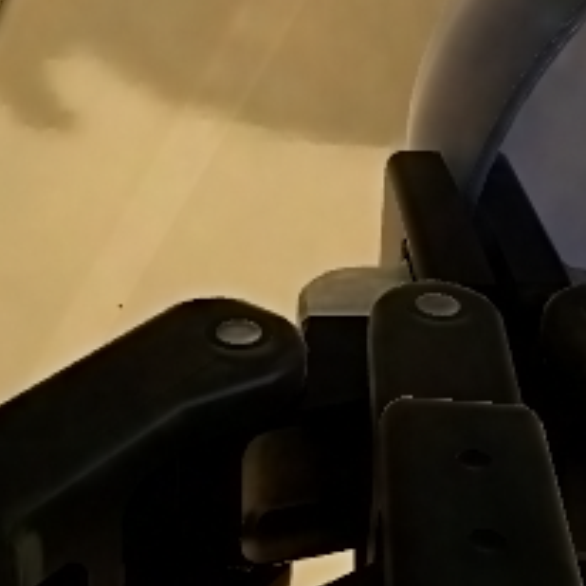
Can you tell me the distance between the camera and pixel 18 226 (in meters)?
0.28

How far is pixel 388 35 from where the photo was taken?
0.27 meters

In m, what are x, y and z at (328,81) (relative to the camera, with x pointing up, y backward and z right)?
(0.040, -0.271, 0.007)

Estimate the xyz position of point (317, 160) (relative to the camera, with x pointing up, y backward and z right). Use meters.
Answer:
(0.026, -0.279, 0.005)

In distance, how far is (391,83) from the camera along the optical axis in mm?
272

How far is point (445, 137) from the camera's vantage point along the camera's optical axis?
0.548ft

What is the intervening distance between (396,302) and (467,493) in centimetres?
3.4

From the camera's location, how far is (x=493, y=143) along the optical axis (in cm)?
15.4

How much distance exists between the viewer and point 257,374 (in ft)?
0.39

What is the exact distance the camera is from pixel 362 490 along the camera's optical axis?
0.13m

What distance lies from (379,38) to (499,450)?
17.5cm

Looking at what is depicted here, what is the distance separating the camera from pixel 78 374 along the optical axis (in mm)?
116

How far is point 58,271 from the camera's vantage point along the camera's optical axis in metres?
0.28

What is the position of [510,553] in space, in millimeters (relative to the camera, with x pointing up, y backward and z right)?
(-16, -92, 14)
